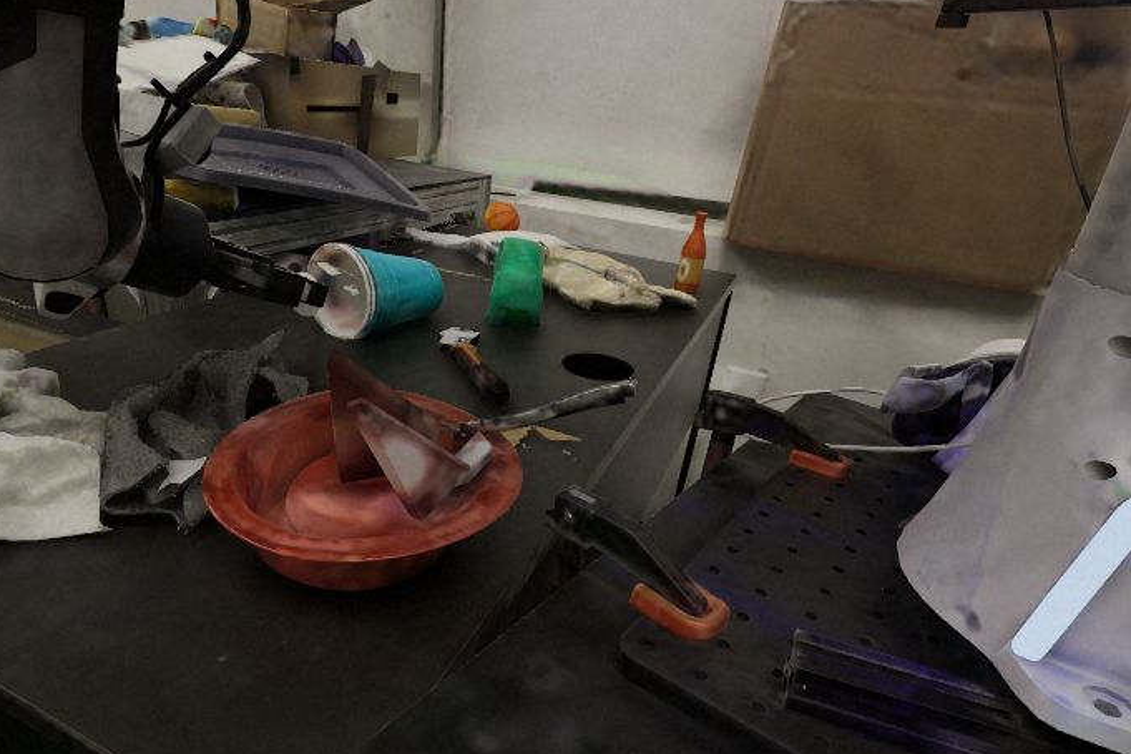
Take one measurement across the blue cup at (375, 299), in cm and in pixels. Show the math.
True span: about 7.7 cm
Edge pixels: (375, 252), (375, 330)
Span in the image = 330 - 252 = 78 px
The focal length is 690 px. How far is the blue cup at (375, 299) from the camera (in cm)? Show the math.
Distance = focal length * true span / span in the image = 690 * 7.7 / 78 = 68.1 cm
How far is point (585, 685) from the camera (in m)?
0.304
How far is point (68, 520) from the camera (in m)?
0.389
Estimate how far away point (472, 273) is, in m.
0.964
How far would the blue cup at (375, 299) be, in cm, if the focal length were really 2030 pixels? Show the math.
Distance = focal length * true span / span in the image = 2030 * 7.7 / 78 = 200.4 cm
